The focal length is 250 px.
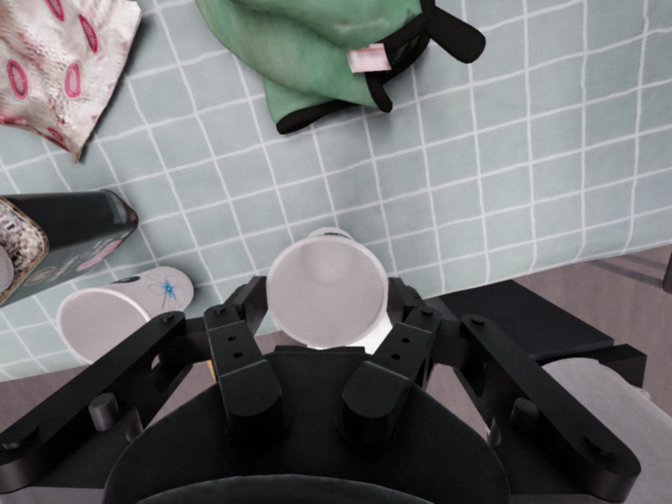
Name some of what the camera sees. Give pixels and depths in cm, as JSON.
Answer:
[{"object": "paper cup", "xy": [324, 273], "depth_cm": 22.6}, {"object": "dark green tin", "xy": [66, 235], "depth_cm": 18.3}]

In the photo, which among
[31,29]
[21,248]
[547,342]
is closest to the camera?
[21,248]

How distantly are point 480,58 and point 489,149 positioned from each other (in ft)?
0.245

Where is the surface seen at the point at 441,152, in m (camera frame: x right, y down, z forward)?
(0.099, -0.093, 0.235)

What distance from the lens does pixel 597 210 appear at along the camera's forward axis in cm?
24.9

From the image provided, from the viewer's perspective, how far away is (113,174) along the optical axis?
0.238m

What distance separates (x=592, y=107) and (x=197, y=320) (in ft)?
1.146

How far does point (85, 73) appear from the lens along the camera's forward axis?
0.679 ft

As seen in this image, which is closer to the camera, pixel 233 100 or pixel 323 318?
pixel 323 318

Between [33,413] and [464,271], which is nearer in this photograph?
[33,413]

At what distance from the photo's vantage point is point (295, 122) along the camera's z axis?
205mm

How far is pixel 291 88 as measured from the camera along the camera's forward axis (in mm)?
188

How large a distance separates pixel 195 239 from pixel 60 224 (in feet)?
0.306

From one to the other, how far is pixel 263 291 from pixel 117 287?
5.49 inches

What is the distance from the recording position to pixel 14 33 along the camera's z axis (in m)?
0.190

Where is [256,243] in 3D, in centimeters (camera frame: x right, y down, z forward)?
(-8.1, -0.8, 25.7)

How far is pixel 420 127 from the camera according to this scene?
229 mm

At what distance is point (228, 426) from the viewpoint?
0.189 feet
